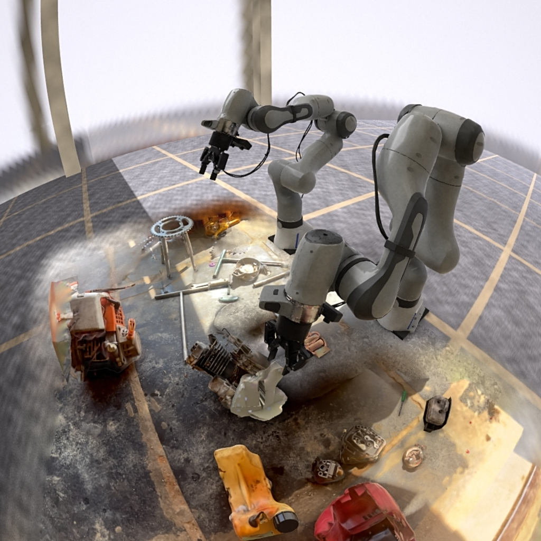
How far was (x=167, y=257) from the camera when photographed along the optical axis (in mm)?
1062

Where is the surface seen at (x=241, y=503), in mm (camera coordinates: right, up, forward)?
(-64, -509, 449)

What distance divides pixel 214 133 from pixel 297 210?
18.81 inches

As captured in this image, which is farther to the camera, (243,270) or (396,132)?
(243,270)

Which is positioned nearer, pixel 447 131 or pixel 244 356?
pixel 447 131

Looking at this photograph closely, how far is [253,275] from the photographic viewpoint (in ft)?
3.551

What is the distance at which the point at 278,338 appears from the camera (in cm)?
60.9

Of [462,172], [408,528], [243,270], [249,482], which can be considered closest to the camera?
[408,528]

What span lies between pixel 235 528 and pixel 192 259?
0.966m

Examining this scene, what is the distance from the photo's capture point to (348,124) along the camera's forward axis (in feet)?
3.230

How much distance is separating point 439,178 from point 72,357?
3.599 ft

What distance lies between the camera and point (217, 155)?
873 mm

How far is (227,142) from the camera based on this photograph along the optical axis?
870 mm

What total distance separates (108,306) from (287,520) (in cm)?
72.3

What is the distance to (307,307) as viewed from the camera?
51.7 centimetres

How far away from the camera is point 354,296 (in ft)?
1.559

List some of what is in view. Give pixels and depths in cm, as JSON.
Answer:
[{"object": "engine", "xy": [204, 357], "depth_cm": 65.9}, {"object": "orange fuel tank", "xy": [247, 478], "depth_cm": 50.0}]

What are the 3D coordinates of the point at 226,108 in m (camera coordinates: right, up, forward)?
(-0.147, 0.548, 0.811)
